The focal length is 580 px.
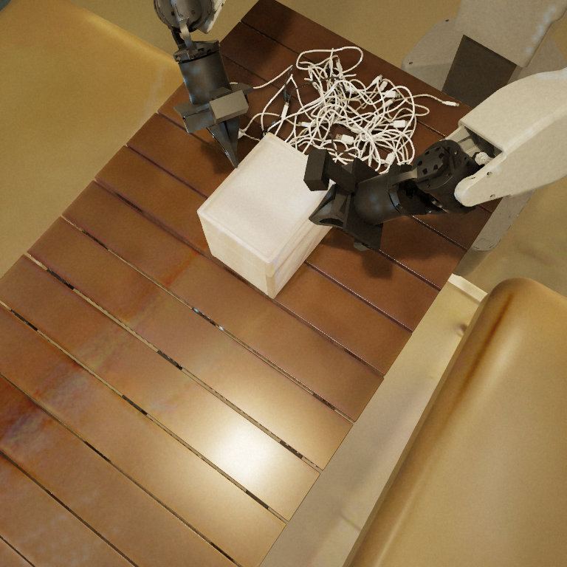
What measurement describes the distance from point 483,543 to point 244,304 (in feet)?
2.203

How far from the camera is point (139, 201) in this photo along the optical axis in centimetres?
98.4

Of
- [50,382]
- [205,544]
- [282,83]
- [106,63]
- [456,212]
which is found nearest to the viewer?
[456,212]

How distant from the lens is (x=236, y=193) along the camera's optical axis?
81.7 cm

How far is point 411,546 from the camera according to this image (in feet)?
3.622

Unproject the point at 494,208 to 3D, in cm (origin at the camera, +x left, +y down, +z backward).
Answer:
(-35.7, -12.7, -97.4)

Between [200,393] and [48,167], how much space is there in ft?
2.552

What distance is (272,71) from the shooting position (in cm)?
107.2

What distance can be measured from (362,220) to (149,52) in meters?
1.001

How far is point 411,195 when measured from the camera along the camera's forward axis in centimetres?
69.4

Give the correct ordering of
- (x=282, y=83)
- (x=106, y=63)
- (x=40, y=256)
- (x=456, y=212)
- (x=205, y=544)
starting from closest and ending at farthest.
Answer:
(x=456, y=212)
(x=205, y=544)
(x=40, y=256)
(x=282, y=83)
(x=106, y=63)

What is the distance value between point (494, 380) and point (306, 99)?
691 mm

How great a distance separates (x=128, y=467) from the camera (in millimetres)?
840

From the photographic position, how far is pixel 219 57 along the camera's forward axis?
2.444 ft

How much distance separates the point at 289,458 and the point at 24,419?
40.0 centimetres

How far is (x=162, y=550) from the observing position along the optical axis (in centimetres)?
80.3

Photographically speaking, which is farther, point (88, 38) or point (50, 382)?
point (88, 38)

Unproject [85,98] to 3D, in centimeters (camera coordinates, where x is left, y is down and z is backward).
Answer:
(48.8, -45.5, -141.7)

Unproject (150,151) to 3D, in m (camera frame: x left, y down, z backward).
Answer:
(0.234, -0.233, -1.016)

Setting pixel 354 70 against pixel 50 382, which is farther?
pixel 354 70

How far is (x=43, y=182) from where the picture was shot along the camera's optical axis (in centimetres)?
134.0

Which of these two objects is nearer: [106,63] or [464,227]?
[464,227]

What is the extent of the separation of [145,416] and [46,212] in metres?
0.667
